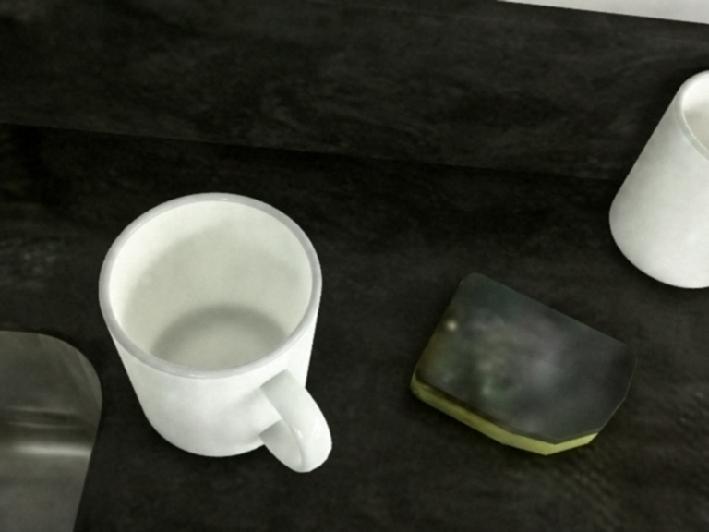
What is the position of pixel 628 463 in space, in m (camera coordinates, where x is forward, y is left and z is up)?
(0.329, -0.126, -0.091)

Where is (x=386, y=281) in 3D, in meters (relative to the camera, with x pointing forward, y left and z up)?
(0.371, -0.016, -0.008)

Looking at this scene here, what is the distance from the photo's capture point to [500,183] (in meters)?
0.417

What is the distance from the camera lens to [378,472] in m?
0.315

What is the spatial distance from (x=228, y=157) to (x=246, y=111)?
31 millimetres

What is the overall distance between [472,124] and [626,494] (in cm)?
20.2

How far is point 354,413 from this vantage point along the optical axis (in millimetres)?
329

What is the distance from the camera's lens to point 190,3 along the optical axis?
0.334 meters

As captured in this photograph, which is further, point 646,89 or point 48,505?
point 48,505

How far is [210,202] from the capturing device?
278 mm

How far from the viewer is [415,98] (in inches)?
14.92

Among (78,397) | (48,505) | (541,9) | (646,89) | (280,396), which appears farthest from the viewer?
(48,505)

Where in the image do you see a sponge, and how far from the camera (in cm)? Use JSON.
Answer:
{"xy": [472, 377], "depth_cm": 32.3}

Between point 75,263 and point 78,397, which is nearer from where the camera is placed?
point 75,263

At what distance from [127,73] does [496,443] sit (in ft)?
0.854

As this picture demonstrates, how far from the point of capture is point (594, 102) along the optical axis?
0.377m

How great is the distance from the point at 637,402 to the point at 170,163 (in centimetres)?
27.4

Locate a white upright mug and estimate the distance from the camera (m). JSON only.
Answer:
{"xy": [176, 273], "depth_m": 0.305}

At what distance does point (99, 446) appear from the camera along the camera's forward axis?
1.011 feet
